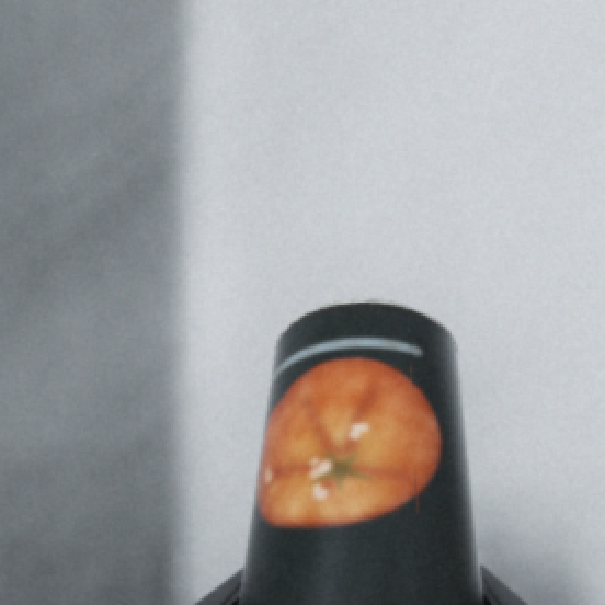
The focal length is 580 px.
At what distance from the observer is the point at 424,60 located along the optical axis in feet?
0.626

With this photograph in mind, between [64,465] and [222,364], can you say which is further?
[64,465]

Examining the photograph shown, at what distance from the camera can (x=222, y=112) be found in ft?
0.743

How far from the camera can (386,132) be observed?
0.195m

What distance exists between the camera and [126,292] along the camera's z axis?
0.242 metres

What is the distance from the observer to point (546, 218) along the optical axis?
0.552ft

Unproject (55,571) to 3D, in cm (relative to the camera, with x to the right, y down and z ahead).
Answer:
(-10.0, 11.2, 24.8)

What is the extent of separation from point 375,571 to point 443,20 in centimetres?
17.4

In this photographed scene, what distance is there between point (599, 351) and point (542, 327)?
1.8cm

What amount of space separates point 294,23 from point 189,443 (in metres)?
0.158

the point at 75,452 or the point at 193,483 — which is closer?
the point at 193,483

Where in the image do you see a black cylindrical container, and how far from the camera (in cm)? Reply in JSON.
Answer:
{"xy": [340, 560], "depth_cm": 7.9}

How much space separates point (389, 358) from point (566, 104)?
0.116 m

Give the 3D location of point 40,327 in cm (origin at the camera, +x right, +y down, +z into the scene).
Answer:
(-10.9, 1.2, 26.2)

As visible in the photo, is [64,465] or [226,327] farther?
[64,465]

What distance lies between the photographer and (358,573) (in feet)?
0.255

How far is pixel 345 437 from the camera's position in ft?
0.302

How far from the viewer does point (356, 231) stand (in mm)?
197
